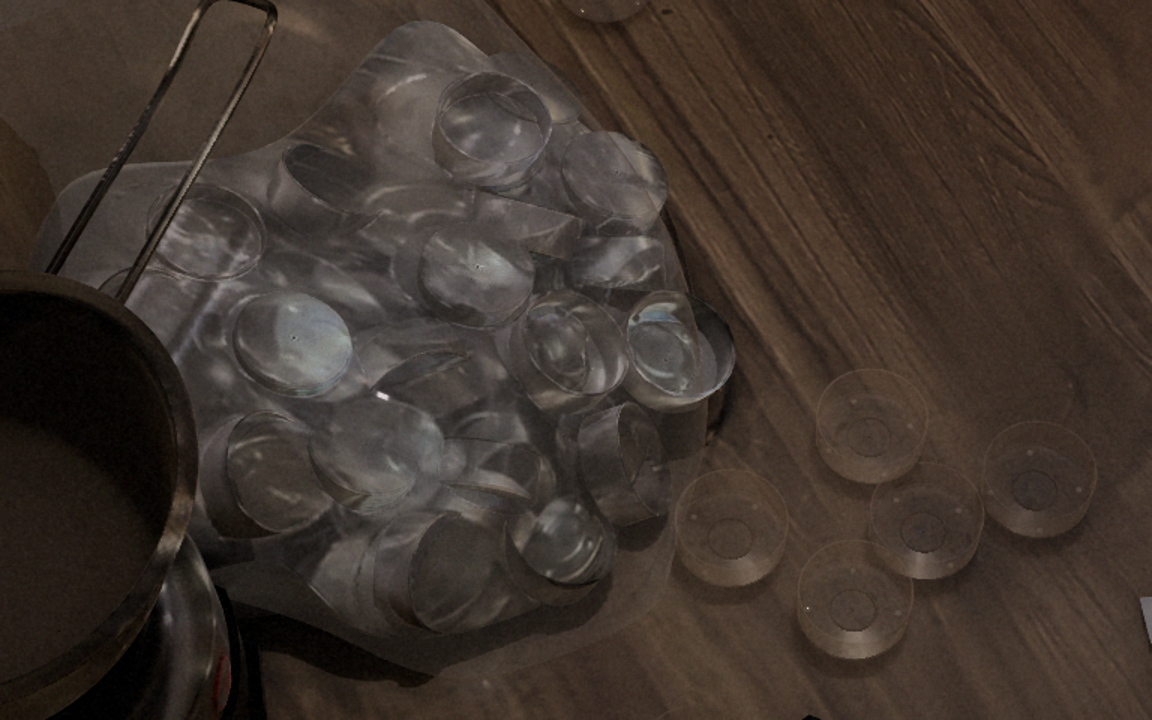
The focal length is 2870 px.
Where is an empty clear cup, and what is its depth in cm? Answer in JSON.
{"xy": [1020, 512], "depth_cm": 93.8}
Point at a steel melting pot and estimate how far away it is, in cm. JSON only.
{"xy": [123, 518], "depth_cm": 84.6}
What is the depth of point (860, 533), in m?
0.939
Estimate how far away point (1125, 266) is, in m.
0.989
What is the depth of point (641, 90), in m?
1.031
